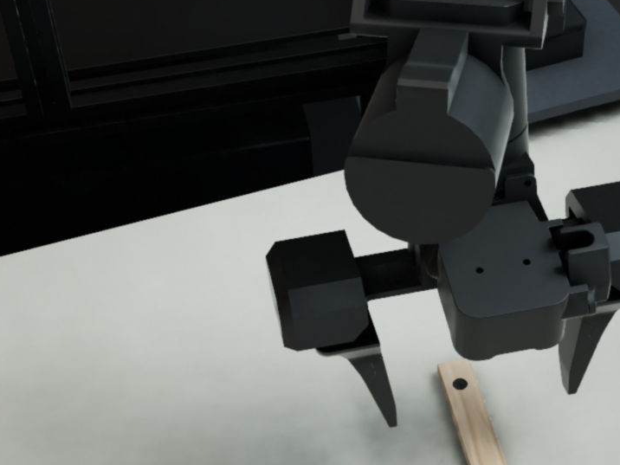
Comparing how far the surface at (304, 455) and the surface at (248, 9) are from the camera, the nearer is the surface at (304, 455).
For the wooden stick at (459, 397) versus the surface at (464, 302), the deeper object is the wooden stick at (459, 397).
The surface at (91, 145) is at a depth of 128.4 cm.
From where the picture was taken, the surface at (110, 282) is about 84.4 cm away.
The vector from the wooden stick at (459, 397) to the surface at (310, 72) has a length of 34.0 cm.
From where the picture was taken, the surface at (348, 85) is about 103.8 cm away.
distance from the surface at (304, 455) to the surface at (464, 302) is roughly 18.9 cm
